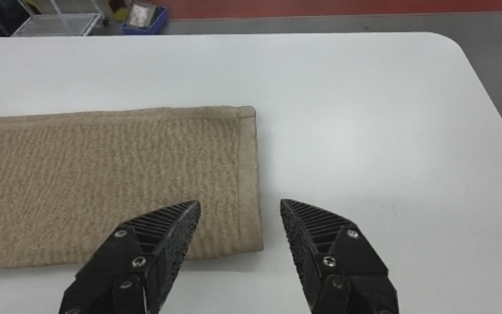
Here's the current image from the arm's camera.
I need to move sideways to line up with the point at (x=33, y=226), and the move is 18.7 centimetres to the left.
Distance from the claw tips to the point at (x=217, y=43) is estimated at 27.8 centimetres.
The point at (x=8, y=218) lies roughly 22.6 centimetres from the fingertips.
The TCP, moving up or down in the tool frame to center on the point at (x=33, y=226), needs to go 4.4 centimetres down.
Counting only the direction the gripper points, the point at (x=33, y=226) is ahead of the jaw tips by 4.5 centimetres.
